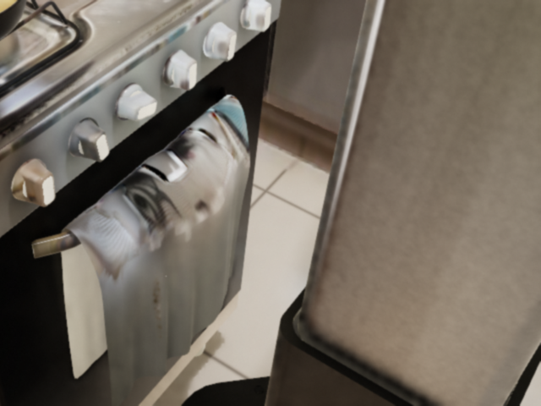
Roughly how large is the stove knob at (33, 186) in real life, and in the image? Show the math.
True size ≈ 3.4 cm
Opposite edges: (29, 202), (41, 161)
Size in the image = √((41 − 29)² + (202 − 161)²) = 43 px
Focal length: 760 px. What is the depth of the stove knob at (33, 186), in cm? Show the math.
Depth = focal length × true size ÷ size in the image = 760 × 3.4 ÷ 43 = 60.1 cm
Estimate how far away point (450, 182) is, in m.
0.333
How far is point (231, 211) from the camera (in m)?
0.889
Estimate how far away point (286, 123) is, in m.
1.750
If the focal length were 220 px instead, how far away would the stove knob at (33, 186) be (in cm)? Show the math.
Depth = focal length × true size ÷ size in the image = 220 × 3.4 ÷ 43 = 17.4 cm
